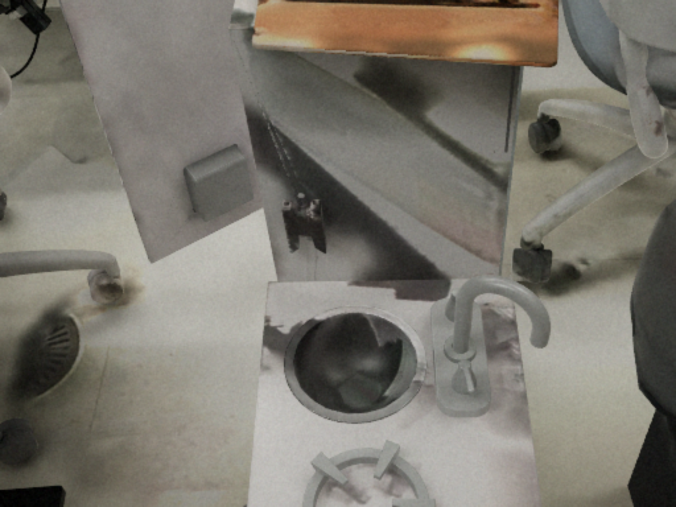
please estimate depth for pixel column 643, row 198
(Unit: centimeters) 180.0 cm
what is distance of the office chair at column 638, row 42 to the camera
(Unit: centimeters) 131.6 cm
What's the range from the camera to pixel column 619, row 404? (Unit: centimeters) 148.3 cm
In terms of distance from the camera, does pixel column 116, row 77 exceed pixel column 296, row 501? yes
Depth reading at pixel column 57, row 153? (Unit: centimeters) 203.4 cm
